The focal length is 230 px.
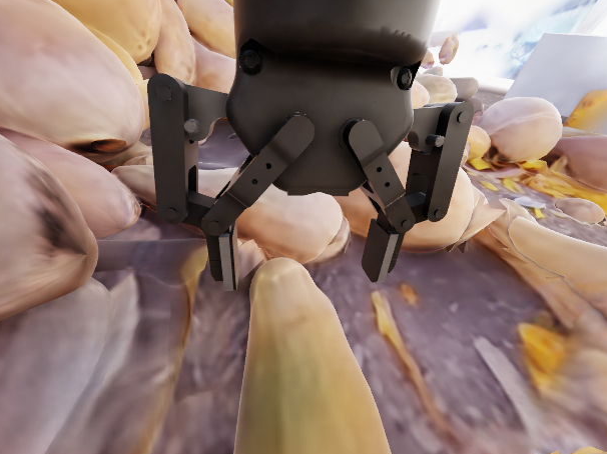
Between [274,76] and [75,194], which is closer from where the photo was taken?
[274,76]

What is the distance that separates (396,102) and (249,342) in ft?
0.592

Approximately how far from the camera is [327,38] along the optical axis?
0.065 m

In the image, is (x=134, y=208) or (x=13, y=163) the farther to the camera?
(x=134, y=208)

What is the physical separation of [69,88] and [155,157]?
264mm

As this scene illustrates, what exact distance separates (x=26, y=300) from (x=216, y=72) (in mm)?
573

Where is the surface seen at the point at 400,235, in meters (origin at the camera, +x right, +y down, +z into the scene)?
(0.057, 0.005, 0.136)

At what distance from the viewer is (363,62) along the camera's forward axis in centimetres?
8.3

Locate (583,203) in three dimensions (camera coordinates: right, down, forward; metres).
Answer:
(0.648, -0.053, 0.539)

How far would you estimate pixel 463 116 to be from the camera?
10.4 centimetres

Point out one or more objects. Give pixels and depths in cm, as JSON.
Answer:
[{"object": "squash", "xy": [279, 416], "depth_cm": 11.7}]

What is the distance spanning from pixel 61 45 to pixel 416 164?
0.359m

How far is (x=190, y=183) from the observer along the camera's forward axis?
0.116 m

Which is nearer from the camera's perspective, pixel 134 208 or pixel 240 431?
pixel 240 431

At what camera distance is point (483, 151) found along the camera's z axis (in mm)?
700

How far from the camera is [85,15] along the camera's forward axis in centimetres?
32.5

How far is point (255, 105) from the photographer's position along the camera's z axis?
8.9 cm

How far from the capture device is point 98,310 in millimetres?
160
